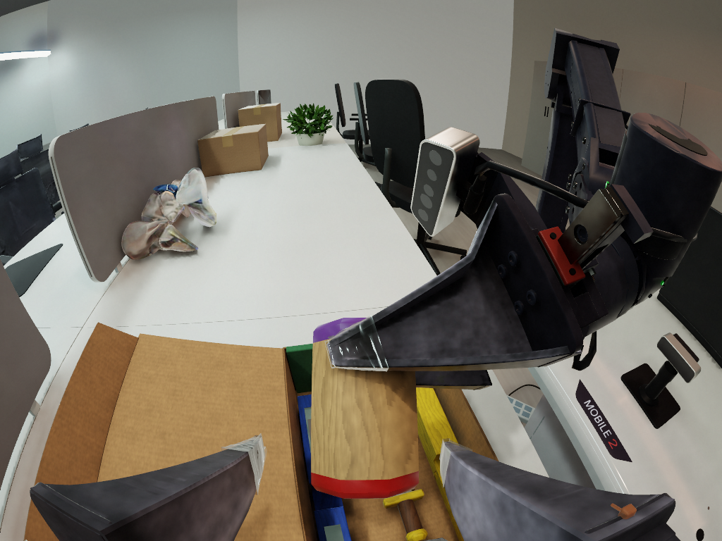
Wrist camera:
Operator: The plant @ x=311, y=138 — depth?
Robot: 1585 mm
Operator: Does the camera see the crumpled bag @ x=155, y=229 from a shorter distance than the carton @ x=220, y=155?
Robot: yes
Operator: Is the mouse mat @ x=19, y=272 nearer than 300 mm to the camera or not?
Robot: no
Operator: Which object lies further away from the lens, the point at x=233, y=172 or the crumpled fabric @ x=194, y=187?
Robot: the point at x=233, y=172
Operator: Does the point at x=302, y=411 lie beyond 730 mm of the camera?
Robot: no
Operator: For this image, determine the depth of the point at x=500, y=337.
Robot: 104 mm
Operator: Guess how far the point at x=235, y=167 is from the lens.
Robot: 1177 mm
